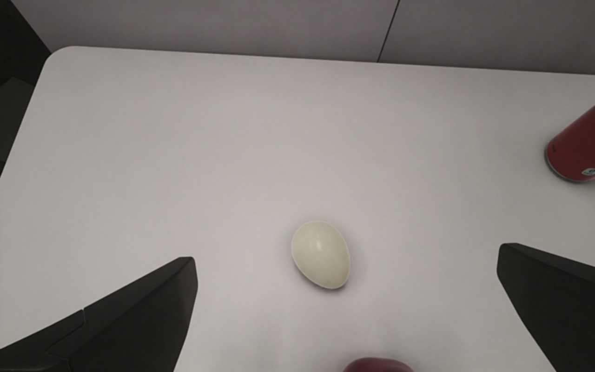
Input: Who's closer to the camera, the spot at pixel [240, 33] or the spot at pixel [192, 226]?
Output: The spot at pixel [192, 226].
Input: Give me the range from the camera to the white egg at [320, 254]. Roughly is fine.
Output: ~12 in.
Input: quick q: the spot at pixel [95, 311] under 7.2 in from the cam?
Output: Yes.
